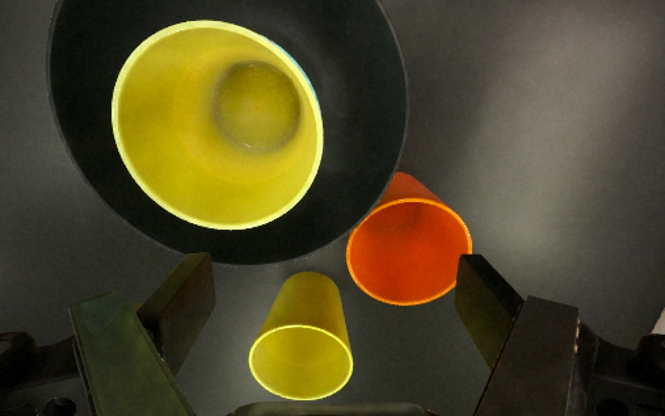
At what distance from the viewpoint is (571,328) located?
0.209 feet

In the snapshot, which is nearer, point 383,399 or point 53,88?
point 53,88

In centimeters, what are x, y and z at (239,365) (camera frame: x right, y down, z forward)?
(-10.1, 17.1, 37.6)

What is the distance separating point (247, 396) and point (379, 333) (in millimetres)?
177

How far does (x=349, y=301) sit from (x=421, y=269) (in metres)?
0.108

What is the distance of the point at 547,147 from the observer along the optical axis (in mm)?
268

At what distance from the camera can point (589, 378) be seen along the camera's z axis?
0.207ft

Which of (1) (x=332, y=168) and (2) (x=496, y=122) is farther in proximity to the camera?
(2) (x=496, y=122)

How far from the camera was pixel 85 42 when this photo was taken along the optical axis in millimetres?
167

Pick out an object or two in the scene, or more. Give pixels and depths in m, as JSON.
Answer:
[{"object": "yellow cup", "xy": [320, 358], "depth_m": 0.297}]

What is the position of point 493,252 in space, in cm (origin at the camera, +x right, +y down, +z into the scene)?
(14.4, 4.0, 30.9)

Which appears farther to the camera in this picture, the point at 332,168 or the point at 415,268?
the point at 415,268

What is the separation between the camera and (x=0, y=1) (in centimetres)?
23.7

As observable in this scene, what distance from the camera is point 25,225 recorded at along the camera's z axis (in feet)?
1.016

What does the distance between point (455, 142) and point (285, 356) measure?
0.226 m

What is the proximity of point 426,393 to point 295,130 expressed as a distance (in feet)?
1.101

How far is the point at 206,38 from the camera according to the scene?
131 mm

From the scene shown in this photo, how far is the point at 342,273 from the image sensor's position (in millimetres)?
322
